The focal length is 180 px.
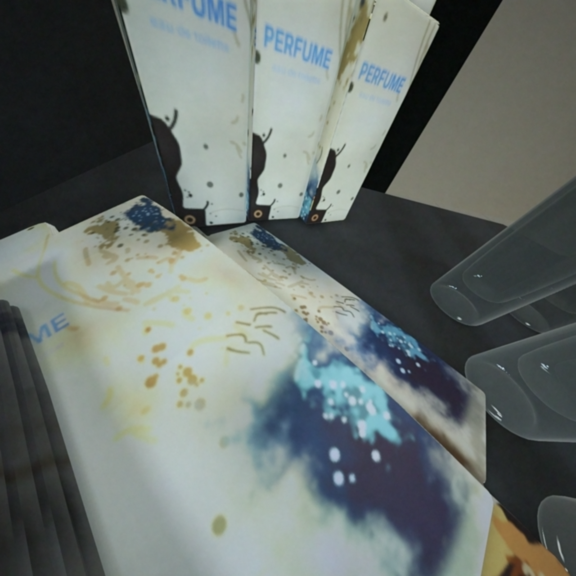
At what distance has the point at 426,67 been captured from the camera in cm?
22.0

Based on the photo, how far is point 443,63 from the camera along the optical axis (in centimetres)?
22.0

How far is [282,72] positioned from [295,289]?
3.39 inches

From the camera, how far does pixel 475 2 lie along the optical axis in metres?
0.188

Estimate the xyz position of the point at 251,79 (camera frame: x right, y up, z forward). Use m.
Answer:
(-0.014, 0.081, 0.069)

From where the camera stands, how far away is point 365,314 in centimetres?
8.1

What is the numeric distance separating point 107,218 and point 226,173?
5.2 cm

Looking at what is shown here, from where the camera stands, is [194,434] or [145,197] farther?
[145,197]

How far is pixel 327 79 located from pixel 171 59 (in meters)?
0.060

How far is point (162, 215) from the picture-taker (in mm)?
65

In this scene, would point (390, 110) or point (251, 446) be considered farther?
point (390, 110)

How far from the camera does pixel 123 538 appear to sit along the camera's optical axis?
0.028 metres

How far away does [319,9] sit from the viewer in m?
0.062

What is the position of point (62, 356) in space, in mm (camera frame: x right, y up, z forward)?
(-49, -15, 39)

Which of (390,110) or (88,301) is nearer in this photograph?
(88,301)

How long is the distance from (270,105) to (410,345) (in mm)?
118

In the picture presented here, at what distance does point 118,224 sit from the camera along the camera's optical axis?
6.4 centimetres
